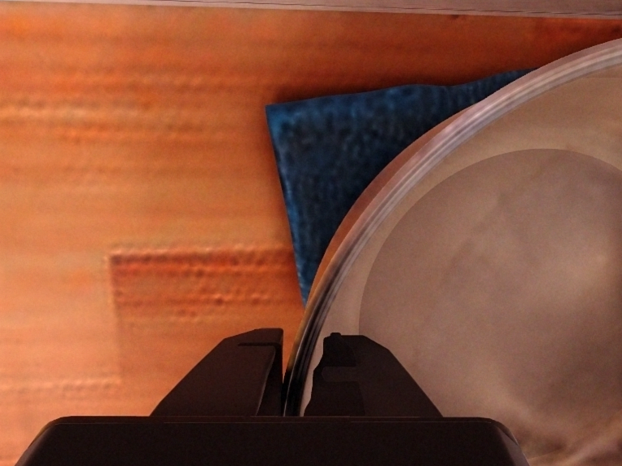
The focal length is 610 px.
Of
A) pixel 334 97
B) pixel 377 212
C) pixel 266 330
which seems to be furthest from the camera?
pixel 334 97

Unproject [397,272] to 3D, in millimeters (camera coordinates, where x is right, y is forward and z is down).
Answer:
(18, 130, 8)

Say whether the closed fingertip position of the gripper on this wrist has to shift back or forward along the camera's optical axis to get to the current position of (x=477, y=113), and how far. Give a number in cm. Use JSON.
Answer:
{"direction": "back", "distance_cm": 2.8}

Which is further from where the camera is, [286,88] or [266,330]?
[286,88]

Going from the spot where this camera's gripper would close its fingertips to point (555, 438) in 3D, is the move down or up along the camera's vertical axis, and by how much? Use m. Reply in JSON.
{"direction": "down", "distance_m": 0.023}

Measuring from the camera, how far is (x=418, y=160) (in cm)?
7.8

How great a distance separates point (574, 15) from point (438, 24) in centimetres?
2.7

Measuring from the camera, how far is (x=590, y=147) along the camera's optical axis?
0.420 feet

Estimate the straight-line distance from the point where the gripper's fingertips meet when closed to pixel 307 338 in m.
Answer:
0.027

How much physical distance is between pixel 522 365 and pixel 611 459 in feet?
0.113

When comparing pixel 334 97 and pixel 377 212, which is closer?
pixel 377 212

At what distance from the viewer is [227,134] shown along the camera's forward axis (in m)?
0.126

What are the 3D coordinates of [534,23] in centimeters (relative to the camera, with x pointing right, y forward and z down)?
(4.7, 12.8, -4.4)

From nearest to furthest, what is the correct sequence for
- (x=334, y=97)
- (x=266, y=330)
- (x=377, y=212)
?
(x=377, y=212) → (x=266, y=330) → (x=334, y=97)

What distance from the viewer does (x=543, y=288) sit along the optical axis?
13.6 cm

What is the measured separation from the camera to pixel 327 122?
121 mm

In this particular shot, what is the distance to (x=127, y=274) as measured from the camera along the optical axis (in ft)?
0.430

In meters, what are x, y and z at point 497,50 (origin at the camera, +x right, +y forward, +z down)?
(0.040, 0.129, -0.039)

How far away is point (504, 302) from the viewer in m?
0.136

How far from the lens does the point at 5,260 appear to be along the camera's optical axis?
0.126 metres

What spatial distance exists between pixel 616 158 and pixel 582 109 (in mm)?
16

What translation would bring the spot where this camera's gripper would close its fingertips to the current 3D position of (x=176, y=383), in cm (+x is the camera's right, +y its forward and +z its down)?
(-2.9, 3.4, 0.7)

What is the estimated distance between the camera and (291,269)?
136 millimetres

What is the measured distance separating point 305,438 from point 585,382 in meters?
0.132

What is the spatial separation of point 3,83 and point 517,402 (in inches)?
5.14

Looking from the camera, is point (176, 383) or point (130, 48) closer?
point (130, 48)

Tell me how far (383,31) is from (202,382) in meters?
0.080
